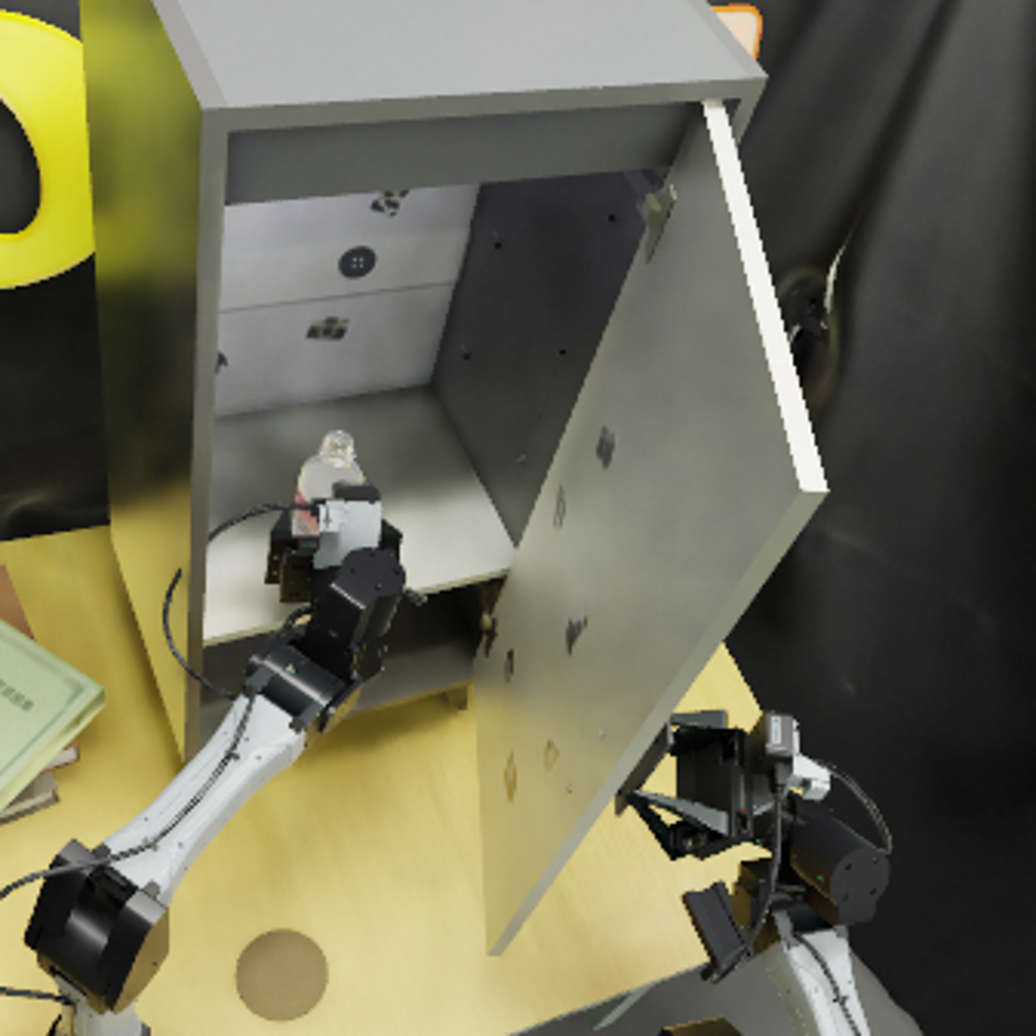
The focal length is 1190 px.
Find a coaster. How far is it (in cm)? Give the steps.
Position in the image: (290, 976)
Edge pixels: (236, 974), (328, 974)
Size in pixels = 328 − 236 = 92 px
Actual size ≈ 10.0 cm
Distance from the camera = focal length × actual size ÷ size in pixels = 1190 × 10.0 ÷ 92 = 129.3 cm
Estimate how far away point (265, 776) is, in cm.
96.9
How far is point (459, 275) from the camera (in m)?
1.296
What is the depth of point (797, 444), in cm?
65.1
